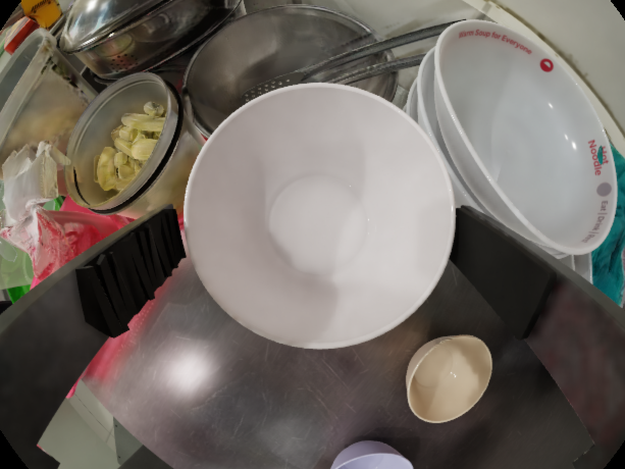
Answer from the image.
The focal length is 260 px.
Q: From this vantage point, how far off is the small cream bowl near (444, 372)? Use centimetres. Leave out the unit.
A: 22.6
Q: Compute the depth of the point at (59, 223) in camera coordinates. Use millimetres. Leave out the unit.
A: 138
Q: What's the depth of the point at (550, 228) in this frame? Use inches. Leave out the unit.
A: 4.9
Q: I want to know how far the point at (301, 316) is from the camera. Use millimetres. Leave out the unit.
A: 91
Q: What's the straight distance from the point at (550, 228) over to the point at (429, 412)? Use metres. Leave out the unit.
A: 0.197
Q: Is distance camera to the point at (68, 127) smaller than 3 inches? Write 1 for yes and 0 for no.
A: 0
